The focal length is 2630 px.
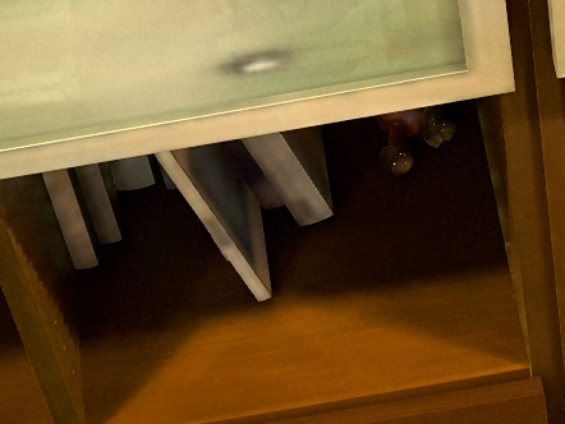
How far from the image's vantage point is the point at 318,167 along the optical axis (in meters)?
2.03

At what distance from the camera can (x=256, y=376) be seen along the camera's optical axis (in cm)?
196.0

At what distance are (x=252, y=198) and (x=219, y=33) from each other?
1.506 feet

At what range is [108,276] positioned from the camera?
2035mm

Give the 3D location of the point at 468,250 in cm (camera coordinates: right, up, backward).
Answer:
(14.2, -3.0, -200.2)

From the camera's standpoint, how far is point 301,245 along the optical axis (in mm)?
2027

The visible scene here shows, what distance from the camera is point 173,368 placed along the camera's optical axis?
6.480ft

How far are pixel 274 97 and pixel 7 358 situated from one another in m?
0.46

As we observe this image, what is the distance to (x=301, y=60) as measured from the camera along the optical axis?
1.61 metres

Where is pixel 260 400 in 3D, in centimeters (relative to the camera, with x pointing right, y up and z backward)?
(-1.7, -14.0, -194.7)

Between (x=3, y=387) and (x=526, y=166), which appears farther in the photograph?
(x=3, y=387)

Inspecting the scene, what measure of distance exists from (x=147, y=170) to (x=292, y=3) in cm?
51.6

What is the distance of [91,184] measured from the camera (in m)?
1.99

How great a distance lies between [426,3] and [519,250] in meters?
0.29

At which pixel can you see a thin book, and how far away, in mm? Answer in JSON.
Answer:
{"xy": [237, 234], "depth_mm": 1956}

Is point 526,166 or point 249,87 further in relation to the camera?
point 526,166

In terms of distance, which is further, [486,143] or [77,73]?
[486,143]

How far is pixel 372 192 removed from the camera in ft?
6.72
